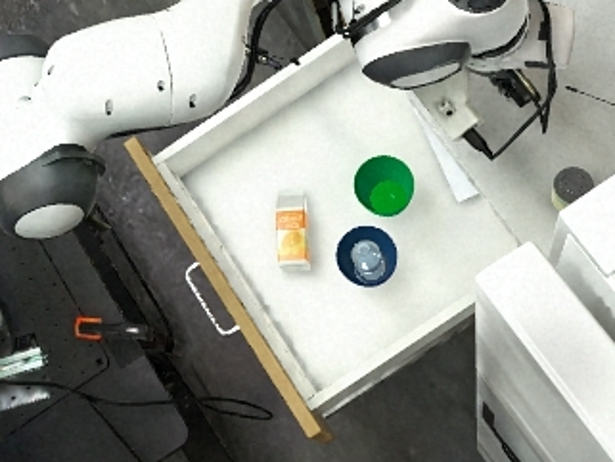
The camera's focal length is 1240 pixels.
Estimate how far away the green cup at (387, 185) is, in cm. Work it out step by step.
Physical size ≈ 7.9 cm
Edge pixels: (354, 185), (413, 185)
Size in pixels = 413 - 354 = 59 px
Distance from the camera = focal length · physical size / size in pixels = 1240 · 7.9 / 59 = 166.0 cm
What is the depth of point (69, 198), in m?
1.170
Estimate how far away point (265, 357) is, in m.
1.529
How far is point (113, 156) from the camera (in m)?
2.573
